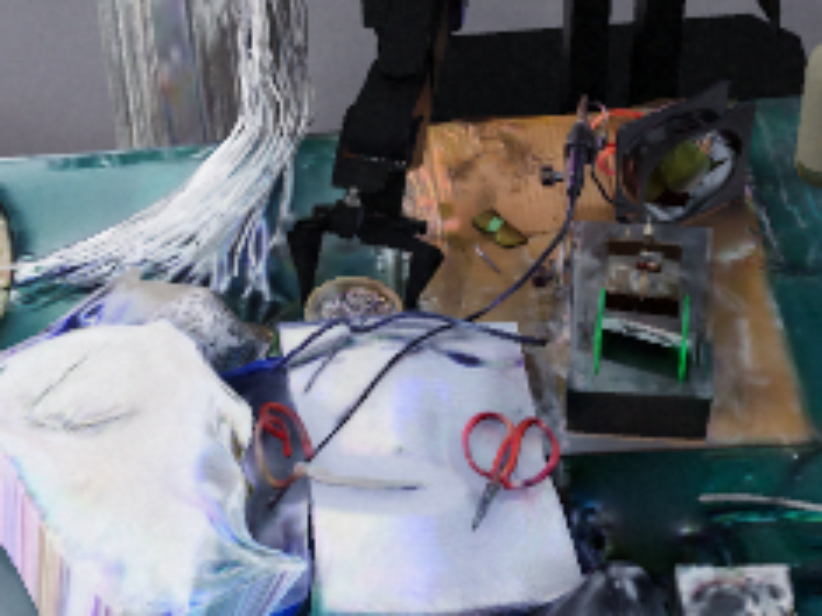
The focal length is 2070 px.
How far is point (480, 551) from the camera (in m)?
1.77
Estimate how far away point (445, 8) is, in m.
2.06
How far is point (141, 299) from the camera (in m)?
1.95
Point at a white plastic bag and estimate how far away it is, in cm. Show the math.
Pixel: (127, 533)
Opposite edges: (21, 577), (251, 406)
Apparent size = sqrt((251 - 21)^2 + (577 - 406)^2) = 287 px
Real size: about 25.2 cm
Depth = focal length * real size / apparent size = 2070 * 25.2 / 287 = 181.8 cm
